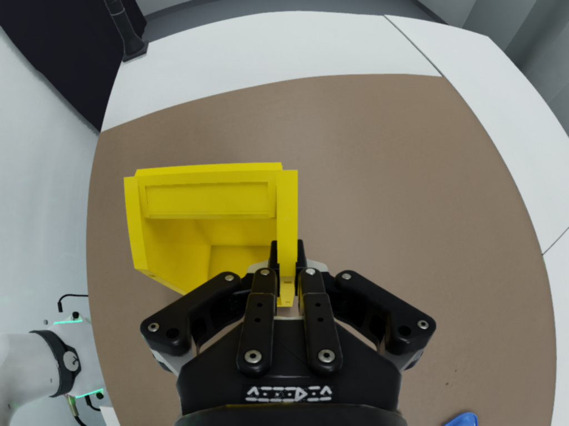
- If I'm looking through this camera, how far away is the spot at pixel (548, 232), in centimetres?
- around 30.5 centimetres
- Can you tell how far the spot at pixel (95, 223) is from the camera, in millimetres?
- around 306 millimetres
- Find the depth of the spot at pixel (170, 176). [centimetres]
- around 13.2 centimetres
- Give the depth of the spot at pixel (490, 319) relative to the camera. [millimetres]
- around 261 millimetres
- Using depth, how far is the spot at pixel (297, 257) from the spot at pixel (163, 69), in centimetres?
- around 51.7 centimetres
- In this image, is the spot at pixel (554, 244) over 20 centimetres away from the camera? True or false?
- true
